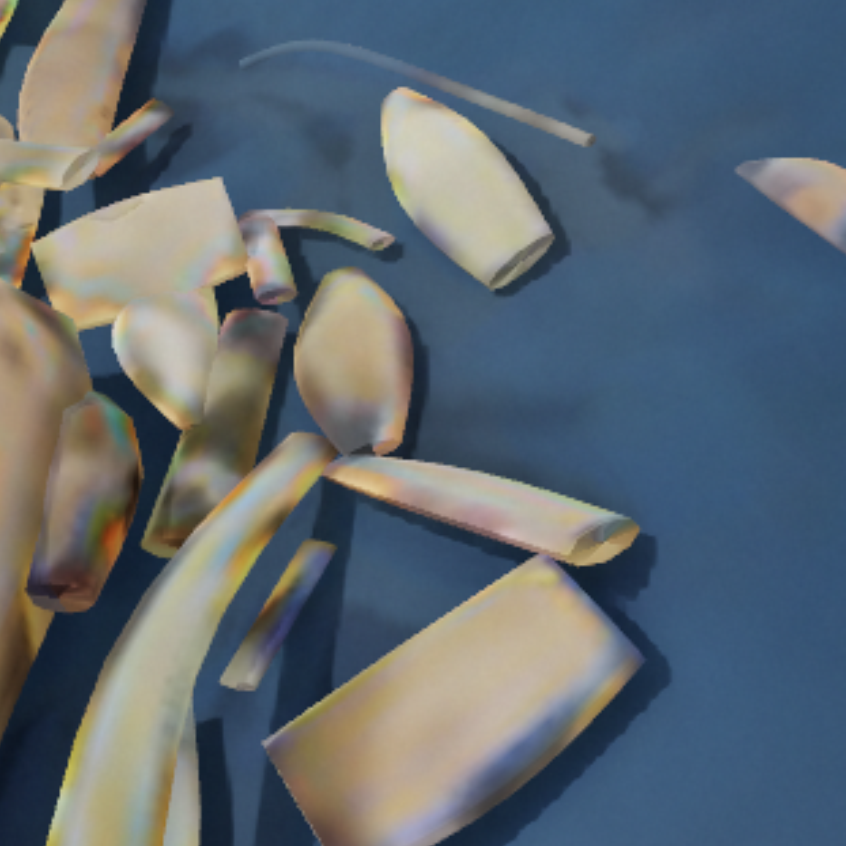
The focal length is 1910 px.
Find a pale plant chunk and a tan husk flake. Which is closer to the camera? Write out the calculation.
Pale plant chunk: pixel (442, 170), depth ≈ 19.7 cm
Tan husk flake: pixel (545, 678), depth ≈ 14.5 cm
Compare the depths: 14.5 < 19.7
Answer: tan husk flake
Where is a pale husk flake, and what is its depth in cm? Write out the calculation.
Pixel: (335, 327)
Edge pixels: (294, 361), (413, 361)
Size in the image = 413 − 294 = 119 px
Real size ≈ 1.2 cm
Depth = focal length × real size / size in the image = 1910 × 1.2 / 119 = 19.3 cm
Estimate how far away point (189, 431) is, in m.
0.189
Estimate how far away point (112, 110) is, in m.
0.243
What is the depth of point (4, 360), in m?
0.183
